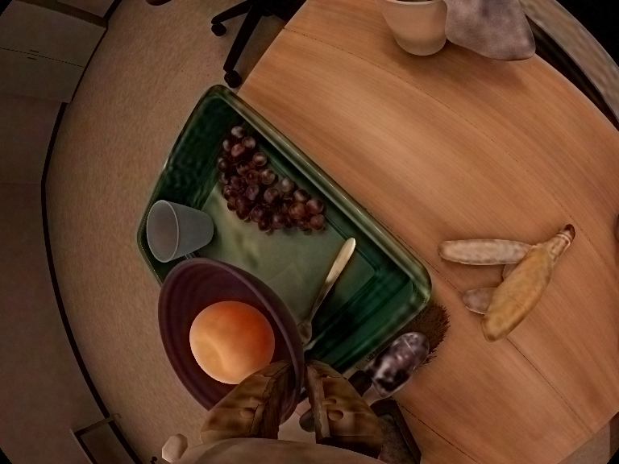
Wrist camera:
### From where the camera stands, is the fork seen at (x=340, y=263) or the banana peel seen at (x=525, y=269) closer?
banana peel

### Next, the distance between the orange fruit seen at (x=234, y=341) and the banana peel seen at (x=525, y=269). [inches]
10.1

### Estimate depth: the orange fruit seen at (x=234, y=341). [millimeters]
172

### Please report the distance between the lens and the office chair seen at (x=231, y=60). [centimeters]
78.4

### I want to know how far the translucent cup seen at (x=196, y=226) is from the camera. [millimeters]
325

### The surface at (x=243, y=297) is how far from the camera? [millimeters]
231

